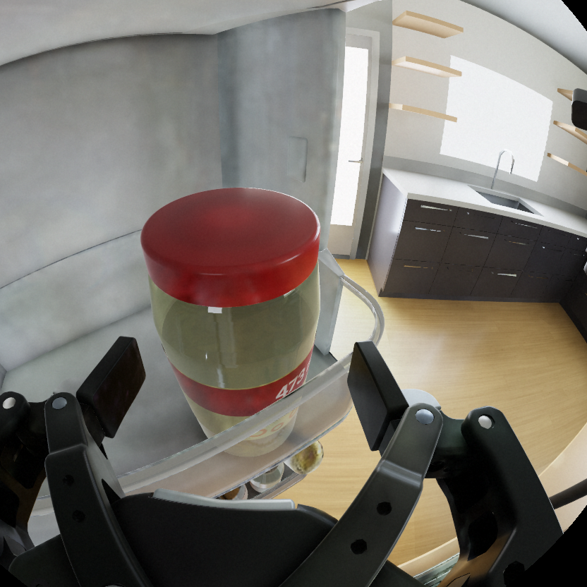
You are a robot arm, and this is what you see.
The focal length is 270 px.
<question>Which is at less depth: the surface at (409, 269) or the surface at (200, 65)?</question>
<answer>surface at (200, 65)</answer>
<question>Which is at less depth: the surface at (111, 122) or the surface at (151, 221)?</question>
<answer>surface at (151, 221)</answer>
<question>Which is at less depth: the surface at (56, 361) or the surface at (376, 370)?</question>
<answer>surface at (376, 370)</answer>
<question>Estimate the distance from the camera to the surface at (300, 221). Report lengths in inches.</question>
<answer>3.5</answer>
<question>Please compute the straight-line distance between the surface at (56, 361) and the surface at (409, 269). Report lengths in inches.</question>
<answer>80.1</answer>
<question>what's the real distance the surface at (151, 221) to the surface at (376, 370)
Report lengths in inches.</question>
<answer>3.6</answer>
<question>distance the surface at (200, 65) and the surface at (300, 221)
Report lengths in inches.</question>
<answer>7.9</answer>
